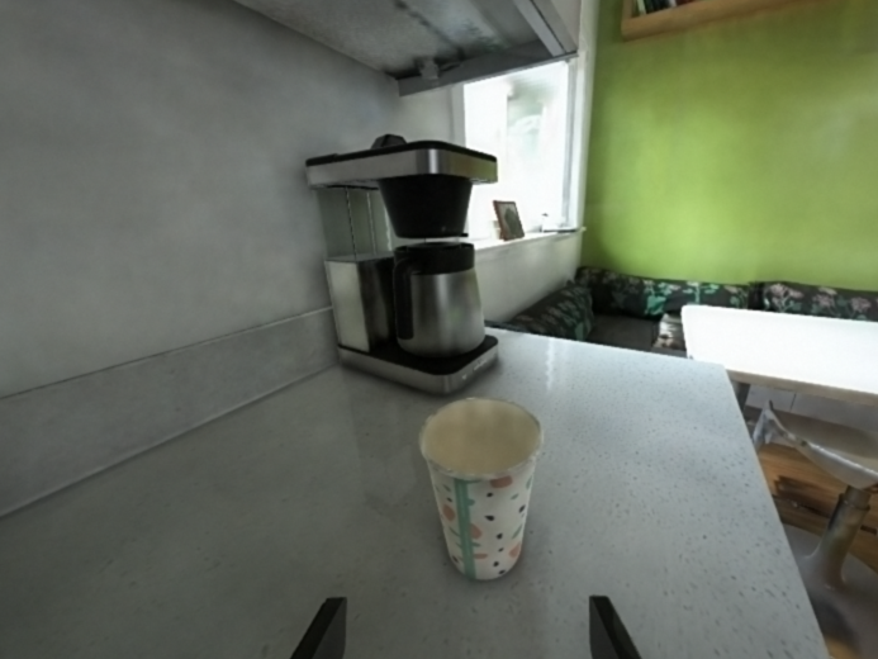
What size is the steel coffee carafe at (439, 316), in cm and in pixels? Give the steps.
Physical size ≈ 16.4 cm
Edges: (435, 251), (442, 357)
Size in the image = √((442 - 435)² + (357 - 251)²) = 106 px
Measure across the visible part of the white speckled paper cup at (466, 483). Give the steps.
Physical size ≈ 7.0 cm
Edges: (430, 476), (529, 497)
Size in the image = √((529 - 430)² + (497 - 476)²) = 101 px
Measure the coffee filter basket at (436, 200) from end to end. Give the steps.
Physical size ≈ 11.9 cm
Edges: (386, 209), (468, 209)
Size in the image = 468 - 386 = 82 px
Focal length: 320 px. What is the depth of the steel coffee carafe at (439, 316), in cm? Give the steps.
Depth = focal length × physical size / size in the image = 320 × 16.4 / 106 = 49.5 cm
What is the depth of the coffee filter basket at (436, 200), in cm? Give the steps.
Depth = focal length × physical size / size in the image = 320 × 11.9 / 82 = 46.4 cm
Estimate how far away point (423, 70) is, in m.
0.622
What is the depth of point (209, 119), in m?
0.410
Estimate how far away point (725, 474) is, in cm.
33.0
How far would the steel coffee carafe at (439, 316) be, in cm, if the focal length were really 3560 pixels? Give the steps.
Depth = focal length × physical size / size in the image = 3560 × 16.4 / 106 = 550.8 cm
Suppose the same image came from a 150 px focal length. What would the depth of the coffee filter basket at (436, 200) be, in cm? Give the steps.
Depth = focal length × physical size / size in the image = 150 × 11.9 / 82 = 21.8 cm
